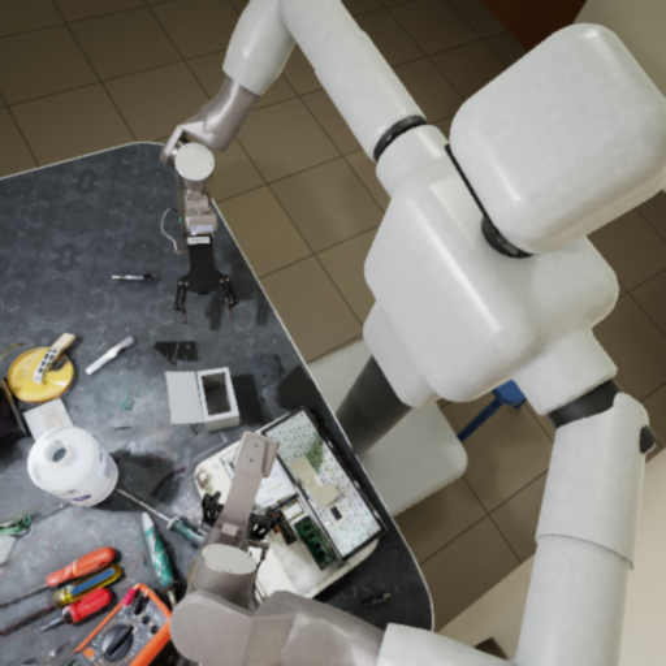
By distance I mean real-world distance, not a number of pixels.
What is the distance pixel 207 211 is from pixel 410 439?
940 mm

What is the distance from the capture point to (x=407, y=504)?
4.740ft

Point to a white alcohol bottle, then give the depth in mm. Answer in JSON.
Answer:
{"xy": [90, 467], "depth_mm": 728}

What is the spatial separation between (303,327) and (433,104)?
4.286 feet

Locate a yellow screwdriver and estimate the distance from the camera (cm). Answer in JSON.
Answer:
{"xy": [108, 576], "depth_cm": 82.0}

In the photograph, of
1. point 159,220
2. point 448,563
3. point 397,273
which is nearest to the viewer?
point 397,273

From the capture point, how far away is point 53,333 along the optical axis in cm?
98.0

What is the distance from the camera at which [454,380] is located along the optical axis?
26.53 inches

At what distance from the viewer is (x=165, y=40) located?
2347 millimetres

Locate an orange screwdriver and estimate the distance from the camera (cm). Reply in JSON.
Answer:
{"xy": [89, 561], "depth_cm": 81.7}

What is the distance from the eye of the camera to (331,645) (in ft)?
1.615

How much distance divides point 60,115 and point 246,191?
776mm

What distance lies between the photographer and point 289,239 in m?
2.035

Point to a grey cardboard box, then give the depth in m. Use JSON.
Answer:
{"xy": [212, 383], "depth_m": 0.971}

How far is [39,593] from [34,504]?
134mm

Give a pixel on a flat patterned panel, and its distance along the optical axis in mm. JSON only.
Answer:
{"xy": [350, 528], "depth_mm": 902}

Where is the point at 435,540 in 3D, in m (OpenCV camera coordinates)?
(0.316, 0.642, 1.673)

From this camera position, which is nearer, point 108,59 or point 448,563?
point 448,563

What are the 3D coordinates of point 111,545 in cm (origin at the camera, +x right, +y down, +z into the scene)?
(-35.1, 33.7, 85.6)

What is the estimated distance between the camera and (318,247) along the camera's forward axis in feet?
6.703

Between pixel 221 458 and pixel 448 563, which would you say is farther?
pixel 448 563

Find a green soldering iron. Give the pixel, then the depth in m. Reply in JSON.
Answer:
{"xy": [152, 544], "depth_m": 0.848}

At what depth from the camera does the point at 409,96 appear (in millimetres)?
710
